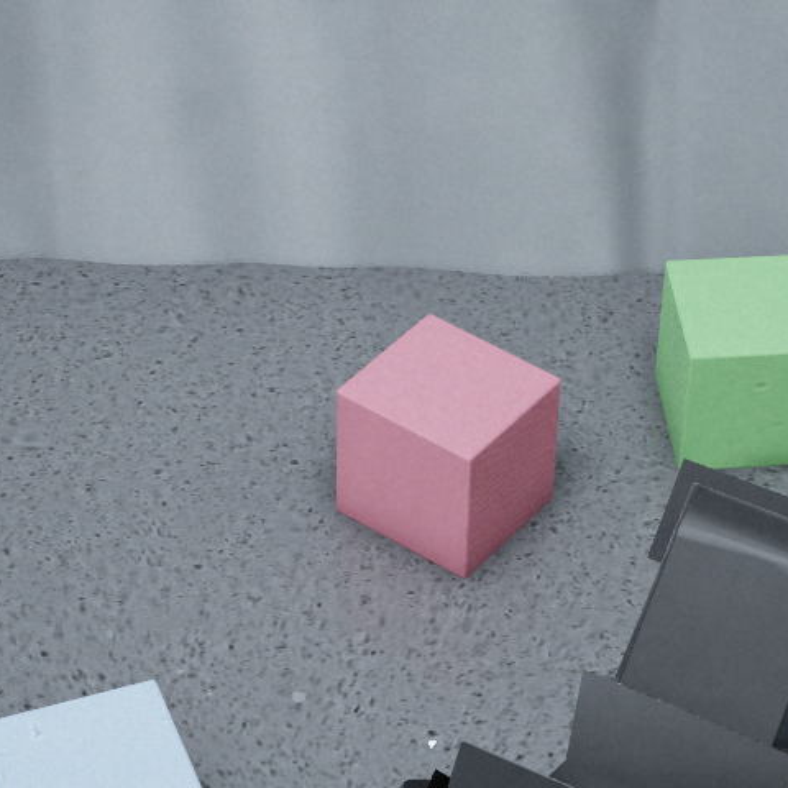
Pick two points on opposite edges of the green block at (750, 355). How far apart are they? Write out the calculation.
True size ≈ 7.3 cm
Edges: (746, 258), (755, 465)
Size in the image = √((755 - 746)² + (465 - 258)²) = 207 px
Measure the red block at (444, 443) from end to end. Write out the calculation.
True size ≈ 7.4 cm
Edges: (395, 542), (494, 345)
Size in the image = √((494 - 395)² + (542 - 345)²) = 220 px
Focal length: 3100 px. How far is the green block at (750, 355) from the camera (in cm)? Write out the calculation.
Distance from the camera = focal length × true size / size in the image = 3100 × 7.3 / 207 = 109.3 cm
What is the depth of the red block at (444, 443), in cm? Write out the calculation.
Distance from the camera = focal length × true size / size in the image = 3100 × 7.4 / 220 = 104.3 cm
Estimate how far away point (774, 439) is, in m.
1.074
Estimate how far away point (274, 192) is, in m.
1.139
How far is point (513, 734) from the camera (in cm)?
98.4
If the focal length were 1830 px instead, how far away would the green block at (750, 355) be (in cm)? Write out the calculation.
Distance from the camera = focal length × true size / size in the image = 1830 × 7.3 / 207 = 64.5 cm
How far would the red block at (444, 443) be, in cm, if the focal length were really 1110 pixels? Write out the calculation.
Distance from the camera = focal length × true size / size in the image = 1110 × 7.4 / 220 = 37.3 cm
